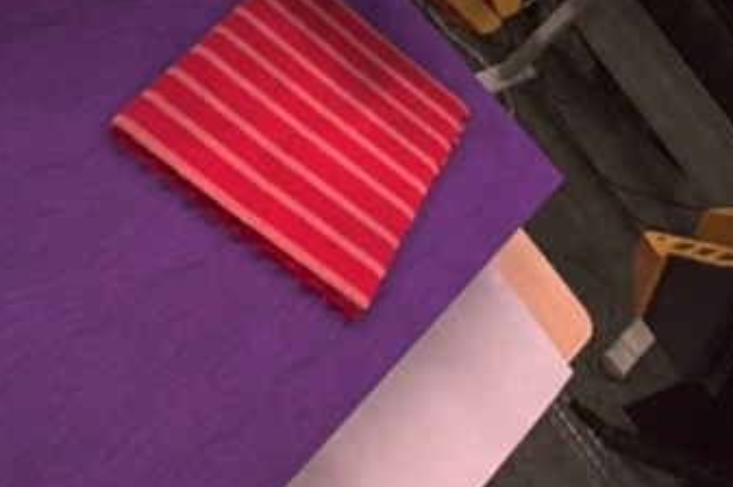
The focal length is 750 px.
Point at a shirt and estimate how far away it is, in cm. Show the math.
Pixel: (325, 188)
Endpoints: (196, 43), (415, 214)
Span in the image = √((415 − 196)² + (214 − 43)²) = 278 px
Real span ≈ 17.0 cm
Depth = focal length × real span / span in the image = 750 × 17.0 / 278 = 45.9 cm
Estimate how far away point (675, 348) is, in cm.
33.1
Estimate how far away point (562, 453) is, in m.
1.537
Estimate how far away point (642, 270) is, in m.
0.345
